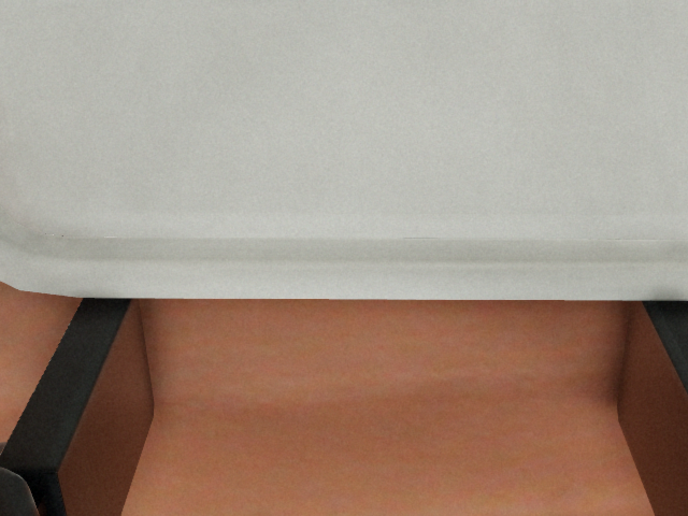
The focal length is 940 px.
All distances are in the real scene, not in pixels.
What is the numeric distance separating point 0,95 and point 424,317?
0.061 m

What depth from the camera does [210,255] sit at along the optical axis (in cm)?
12.2

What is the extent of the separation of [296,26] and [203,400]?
0.198 feet

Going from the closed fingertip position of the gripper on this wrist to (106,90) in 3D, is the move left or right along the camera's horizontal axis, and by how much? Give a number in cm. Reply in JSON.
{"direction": "left", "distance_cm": 3.3}

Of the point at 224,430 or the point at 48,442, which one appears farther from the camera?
the point at 224,430

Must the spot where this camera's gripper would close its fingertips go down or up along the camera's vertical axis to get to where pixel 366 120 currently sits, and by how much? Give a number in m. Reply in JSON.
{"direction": "up", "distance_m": 0.026}

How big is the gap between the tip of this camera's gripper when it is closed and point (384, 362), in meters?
0.007

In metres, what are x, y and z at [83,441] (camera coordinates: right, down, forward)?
(-0.029, 0.020, 0.106)

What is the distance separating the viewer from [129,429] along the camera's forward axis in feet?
0.412

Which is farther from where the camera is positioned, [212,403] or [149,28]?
[212,403]

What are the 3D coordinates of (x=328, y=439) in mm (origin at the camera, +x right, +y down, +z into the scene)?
(-2, 27, 142)

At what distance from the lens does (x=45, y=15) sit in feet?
0.342

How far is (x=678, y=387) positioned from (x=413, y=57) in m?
0.049

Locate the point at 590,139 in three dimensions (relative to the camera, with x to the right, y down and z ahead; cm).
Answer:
(2.9, -1.4, 10.9)

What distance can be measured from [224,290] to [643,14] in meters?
0.061

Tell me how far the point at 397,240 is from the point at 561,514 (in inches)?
2.30

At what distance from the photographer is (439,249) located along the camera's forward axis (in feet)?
0.394

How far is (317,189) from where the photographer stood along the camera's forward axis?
11.3cm

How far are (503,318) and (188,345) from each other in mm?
45

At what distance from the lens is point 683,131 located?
0.356 feet

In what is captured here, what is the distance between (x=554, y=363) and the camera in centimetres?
13.4

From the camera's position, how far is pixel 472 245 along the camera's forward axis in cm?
12.0

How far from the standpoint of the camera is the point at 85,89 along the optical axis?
10.8 cm

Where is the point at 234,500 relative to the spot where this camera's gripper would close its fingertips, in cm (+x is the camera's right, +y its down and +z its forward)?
(-2.3, 2.8, 0.9)

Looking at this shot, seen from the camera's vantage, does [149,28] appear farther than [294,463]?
No
